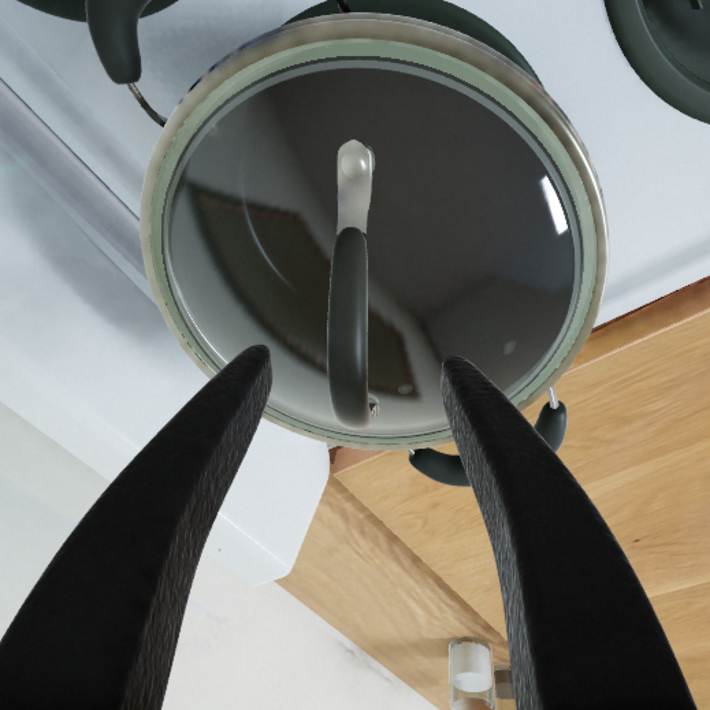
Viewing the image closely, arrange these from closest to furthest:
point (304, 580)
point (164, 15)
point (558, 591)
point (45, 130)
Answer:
point (558, 591), point (164, 15), point (45, 130), point (304, 580)

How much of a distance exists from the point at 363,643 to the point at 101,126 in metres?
0.551

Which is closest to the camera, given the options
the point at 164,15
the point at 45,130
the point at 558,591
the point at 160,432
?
the point at 558,591

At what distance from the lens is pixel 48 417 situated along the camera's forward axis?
28.5 cm

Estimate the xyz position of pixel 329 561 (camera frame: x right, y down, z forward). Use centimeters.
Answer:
(-2.4, 19.7, 50.6)

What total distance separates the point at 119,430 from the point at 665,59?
0.333 metres

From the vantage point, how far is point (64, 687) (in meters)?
0.075

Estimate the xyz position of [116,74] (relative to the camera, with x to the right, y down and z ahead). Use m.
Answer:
(-0.082, -0.097, 0.179)

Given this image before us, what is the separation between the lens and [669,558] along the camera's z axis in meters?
0.401

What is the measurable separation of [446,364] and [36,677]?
0.363ft

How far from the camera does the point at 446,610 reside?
20.76 inches

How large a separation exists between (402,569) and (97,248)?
1.250ft

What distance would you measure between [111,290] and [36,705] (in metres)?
0.272

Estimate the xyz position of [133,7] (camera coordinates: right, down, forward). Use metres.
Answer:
(-0.071, -0.112, 0.165)

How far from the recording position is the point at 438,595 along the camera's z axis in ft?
1.688

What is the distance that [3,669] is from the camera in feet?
0.254

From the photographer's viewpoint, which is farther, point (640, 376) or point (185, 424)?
point (640, 376)

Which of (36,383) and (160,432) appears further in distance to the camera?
(36,383)

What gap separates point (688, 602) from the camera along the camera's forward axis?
1.405 ft

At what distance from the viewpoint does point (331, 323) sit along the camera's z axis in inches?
5.66

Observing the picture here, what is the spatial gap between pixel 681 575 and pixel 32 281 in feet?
1.640

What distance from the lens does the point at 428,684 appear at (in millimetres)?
615
